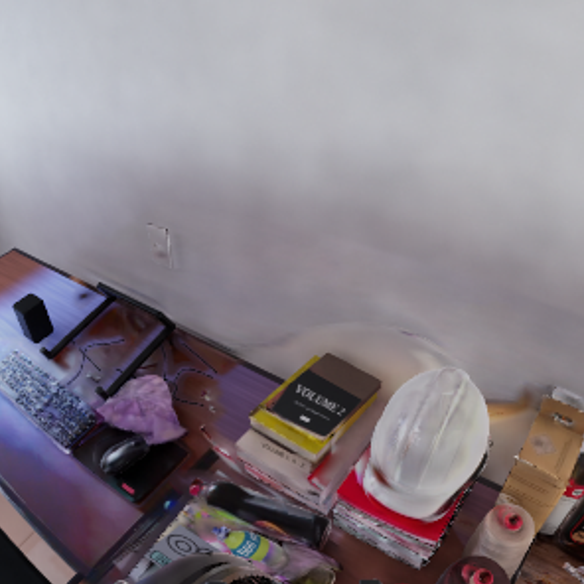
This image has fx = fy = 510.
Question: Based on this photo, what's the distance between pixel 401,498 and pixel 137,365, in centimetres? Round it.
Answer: Approximately 81 centimetres

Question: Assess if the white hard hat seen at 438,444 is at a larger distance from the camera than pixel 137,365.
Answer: No

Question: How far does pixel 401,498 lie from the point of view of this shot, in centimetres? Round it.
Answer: Approximately 80 centimetres

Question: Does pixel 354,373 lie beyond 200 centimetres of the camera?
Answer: No

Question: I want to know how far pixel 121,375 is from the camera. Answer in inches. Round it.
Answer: Approximately 50 inches

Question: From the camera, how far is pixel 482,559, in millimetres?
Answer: Approximately 697 millimetres

